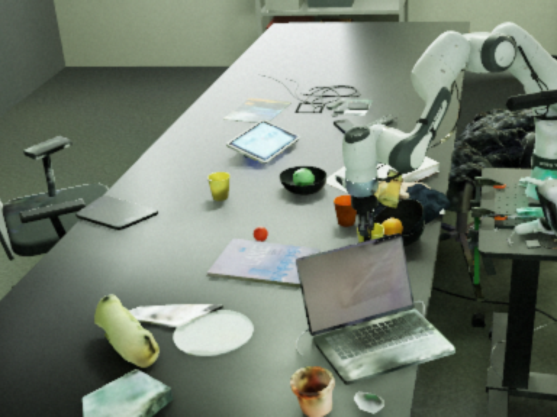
Tell me if the white plate at x=231, y=326 is beyond 4 metres from the camera. Write 1 for yes and 0 for no.
0

Which one's nearer, the open laptop at x=359, y=285 or the flat rectangular slab at x=103, y=216?
open laptop

Compute the depth of the surface at x=319, y=249 in camera coordinates. [metres] Digits only.
2.7

Is the surface at x=395, y=190 nearer the camera than the surface at x=173, y=186, or is it the reverse?
surface at x=395, y=190

